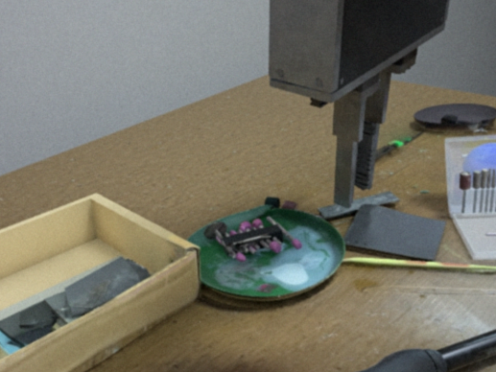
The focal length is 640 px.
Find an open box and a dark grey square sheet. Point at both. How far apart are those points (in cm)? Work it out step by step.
Open box: at (3, 258), depth ≈ 49.4 cm
Dark grey square sheet: at (398, 239), depth ≈ 50.3 cm
Difference across the image ≈ 30.9 cm
Depth difference = 50.3 − 49.4 = 0.9 cm
Straight-line distance = √(difference across the image² + depth difference²) = √(30.9² + 0.9²) = 30.9 cm
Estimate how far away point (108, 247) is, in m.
0.529
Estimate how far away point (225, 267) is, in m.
0.490
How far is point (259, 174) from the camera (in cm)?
64.8
